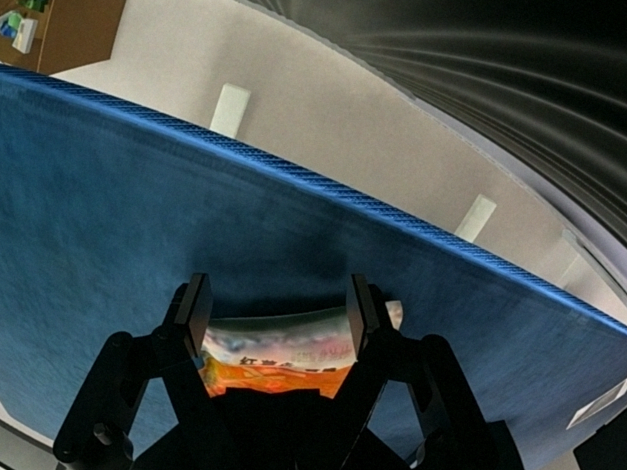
Measured from the camera, the white printed card near (619, 388) is 0.349 m away.
Between pixel (379, 412) and pixel (249, 171), the one that comes first in depth is pixel (249, 171).
The camera's distance to pixel (297, 440) comes out to 0.084 m.
Measured in 3D, the distance from pixel (249, 171) to the white printed card near (619, 388) is 0.661 m.
